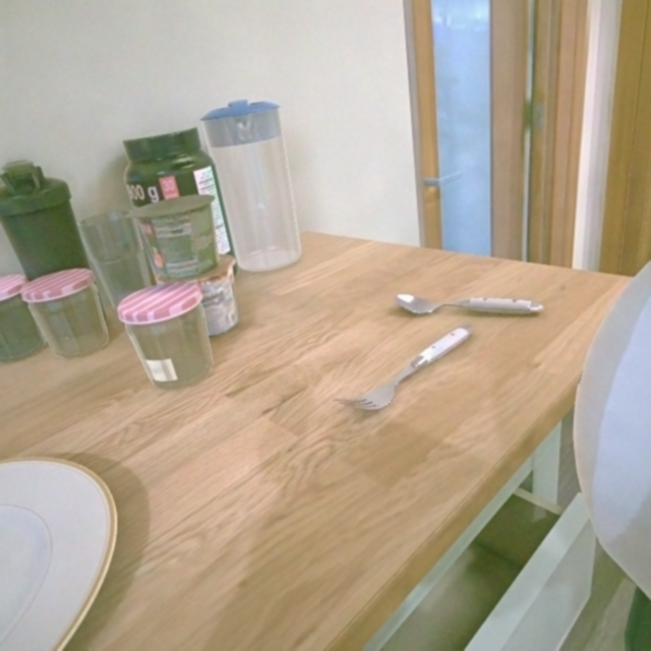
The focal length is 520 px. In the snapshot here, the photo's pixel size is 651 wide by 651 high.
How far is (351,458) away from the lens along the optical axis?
40.6 centimetres

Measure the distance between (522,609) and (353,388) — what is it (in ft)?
0.729

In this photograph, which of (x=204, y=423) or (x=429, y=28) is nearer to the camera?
(x=204, y=423)

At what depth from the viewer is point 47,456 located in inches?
18.44

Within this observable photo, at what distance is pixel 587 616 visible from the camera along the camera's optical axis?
3.841 ft

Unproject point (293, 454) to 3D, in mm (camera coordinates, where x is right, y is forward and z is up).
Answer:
(-26, 420, -105)

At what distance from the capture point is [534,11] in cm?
153.6

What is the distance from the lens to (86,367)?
2.032 feet

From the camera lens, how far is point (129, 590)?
32.5 cm

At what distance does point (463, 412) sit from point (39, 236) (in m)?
0.548

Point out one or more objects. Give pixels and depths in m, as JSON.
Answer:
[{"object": "spoon", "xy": [497, 304], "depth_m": 0.579}, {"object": "green cup", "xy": [182, 224], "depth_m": 0.571}, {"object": "shaker bottle", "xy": [36, 234], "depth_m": 0.641}, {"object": "glass jar", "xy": [170, 347], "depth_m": 0.510}]

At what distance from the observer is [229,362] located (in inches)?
22.75

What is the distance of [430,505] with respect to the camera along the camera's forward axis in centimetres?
35.2

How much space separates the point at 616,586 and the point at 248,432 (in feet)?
3.939

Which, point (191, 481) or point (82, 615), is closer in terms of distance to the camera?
point (82, 615)

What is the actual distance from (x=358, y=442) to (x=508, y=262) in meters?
0.418

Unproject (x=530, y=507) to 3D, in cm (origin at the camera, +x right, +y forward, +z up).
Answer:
(18.8, 47.5, -16.7)

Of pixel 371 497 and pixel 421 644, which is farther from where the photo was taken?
pixel 421 644
